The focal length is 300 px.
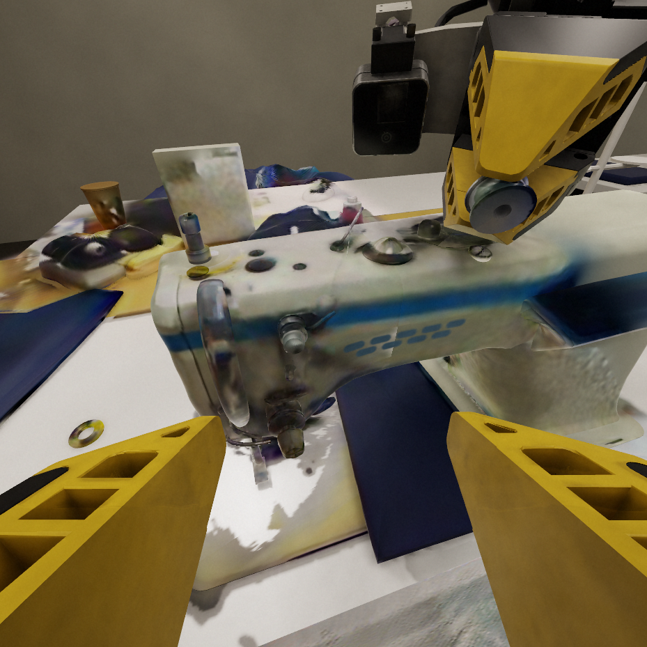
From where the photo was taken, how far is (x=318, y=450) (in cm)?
34.6

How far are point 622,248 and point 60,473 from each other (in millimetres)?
335

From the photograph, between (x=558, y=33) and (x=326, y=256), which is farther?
(x=326, y=256)

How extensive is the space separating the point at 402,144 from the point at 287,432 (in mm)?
200

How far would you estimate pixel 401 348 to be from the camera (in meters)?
0.22

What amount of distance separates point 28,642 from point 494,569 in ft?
0.27

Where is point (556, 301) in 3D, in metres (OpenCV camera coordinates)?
(0.174, -0.017, 0.228)

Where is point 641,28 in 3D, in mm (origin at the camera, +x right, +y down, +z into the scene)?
(104, -97, 97)

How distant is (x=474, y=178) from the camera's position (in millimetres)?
143

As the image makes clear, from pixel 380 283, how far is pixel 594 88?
11.3 cm

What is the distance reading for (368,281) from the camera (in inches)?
7.12

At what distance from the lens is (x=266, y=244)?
0.710 ft

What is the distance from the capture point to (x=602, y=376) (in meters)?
0.34

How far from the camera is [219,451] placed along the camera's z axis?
0.09m

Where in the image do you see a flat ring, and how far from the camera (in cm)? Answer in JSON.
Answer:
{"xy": [75, 443], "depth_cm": 35.0}

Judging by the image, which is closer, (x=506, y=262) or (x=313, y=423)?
(x=506, y=262)

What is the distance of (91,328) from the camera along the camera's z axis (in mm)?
517

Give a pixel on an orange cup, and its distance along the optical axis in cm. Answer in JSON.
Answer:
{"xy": [109, 209], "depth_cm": 82.2}

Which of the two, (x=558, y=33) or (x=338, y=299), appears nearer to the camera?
(x=558, y=33)
